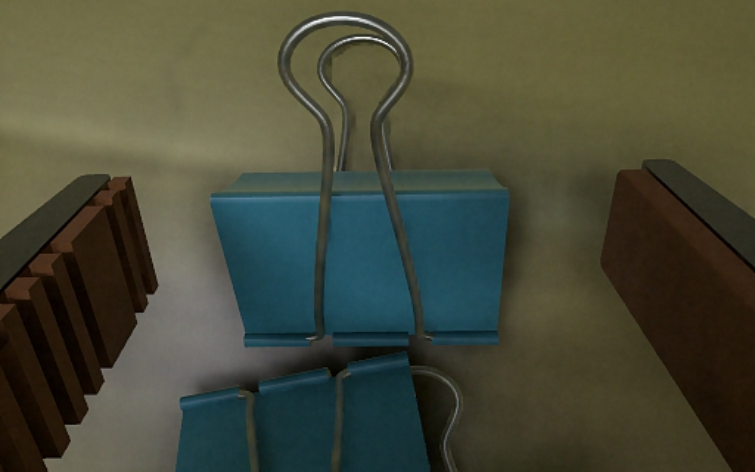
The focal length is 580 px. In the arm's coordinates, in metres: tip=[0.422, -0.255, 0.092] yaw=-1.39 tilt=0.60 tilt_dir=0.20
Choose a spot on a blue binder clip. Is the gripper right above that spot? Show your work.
Blue binder clip: pixel (344, 252)
Where the gripper would land: (379, 232)
Offset right in the picture: about -0.005 m
Offset up in the picture: about -0.003 m
Picture right, in the arm's axes = (cos(yaw), sin(yaw)) = (cos(-1.39), sin(-1.39)) = (0.180, -0.984)
Picture up, in the arm's axes = (-sin(yaw), cos(yaw)) = (0.984, 0.180)
Move = offset right * picture right + offset up * picture up = -0.005 * (0.180, -0.984) + (-0.003) * (0.984, 0.180) = (-0.004, 0.004) m
New position = tip + move = (0.422, -0.255) + (-0.004, 0.004) = (0.418, -0.251) m
Distance to move = sqrt((-0.004)^2 + 0.004^2) = 0.006 m
Lined up (within 0.02 m)? 0.006 < 0.02, so yes
